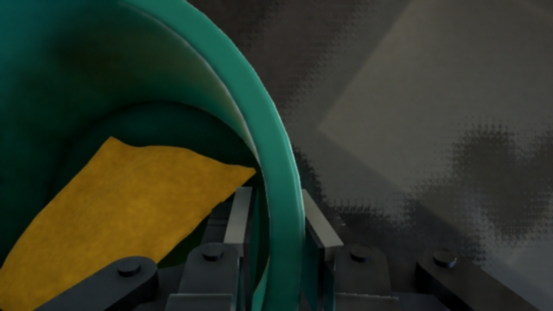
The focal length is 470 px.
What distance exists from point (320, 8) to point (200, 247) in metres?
0.211

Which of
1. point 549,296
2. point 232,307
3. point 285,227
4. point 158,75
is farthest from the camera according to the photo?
point 549,296

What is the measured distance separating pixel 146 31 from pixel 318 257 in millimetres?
92

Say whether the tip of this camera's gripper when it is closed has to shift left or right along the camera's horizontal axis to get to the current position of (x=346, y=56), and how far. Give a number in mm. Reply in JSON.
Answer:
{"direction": "right", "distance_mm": 42}

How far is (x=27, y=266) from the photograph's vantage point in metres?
0.191

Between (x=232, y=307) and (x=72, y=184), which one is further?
(x=72, y=184)

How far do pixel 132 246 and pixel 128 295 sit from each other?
3.59 inches

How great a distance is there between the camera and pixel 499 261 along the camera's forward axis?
0.258m

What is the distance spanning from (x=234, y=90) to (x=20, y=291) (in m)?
0.130

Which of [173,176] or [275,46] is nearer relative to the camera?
[173,176]

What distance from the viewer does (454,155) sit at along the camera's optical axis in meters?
0.268

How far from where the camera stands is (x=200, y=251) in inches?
4.42

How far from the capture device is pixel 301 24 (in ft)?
0.943

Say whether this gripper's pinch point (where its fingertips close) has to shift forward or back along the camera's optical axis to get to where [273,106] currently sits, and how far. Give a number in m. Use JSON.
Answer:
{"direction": "back", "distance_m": 0.023}

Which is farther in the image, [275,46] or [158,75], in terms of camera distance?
[275,46]

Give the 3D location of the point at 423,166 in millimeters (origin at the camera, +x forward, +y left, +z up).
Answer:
(269, -85, -6)

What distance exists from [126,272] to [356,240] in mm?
60

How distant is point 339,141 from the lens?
277mm

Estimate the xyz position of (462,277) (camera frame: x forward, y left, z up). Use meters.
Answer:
(0.103, -0.041, -0.027)

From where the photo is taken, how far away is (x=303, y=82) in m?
0.283

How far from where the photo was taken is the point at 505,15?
0.894 ft

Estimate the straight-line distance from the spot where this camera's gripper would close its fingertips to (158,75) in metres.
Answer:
0.090

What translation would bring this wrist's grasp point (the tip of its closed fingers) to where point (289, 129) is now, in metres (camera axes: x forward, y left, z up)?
(0.132, -0.009, 0.038)

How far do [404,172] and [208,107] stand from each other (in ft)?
0.400

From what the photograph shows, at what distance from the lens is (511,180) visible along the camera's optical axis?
0.262 m

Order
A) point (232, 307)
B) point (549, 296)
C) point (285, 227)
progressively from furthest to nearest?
point (549, 296)
point (285, 227)
point (232, 307)

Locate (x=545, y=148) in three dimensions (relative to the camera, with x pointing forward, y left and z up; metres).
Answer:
(0.262, -0.151, 0.004)
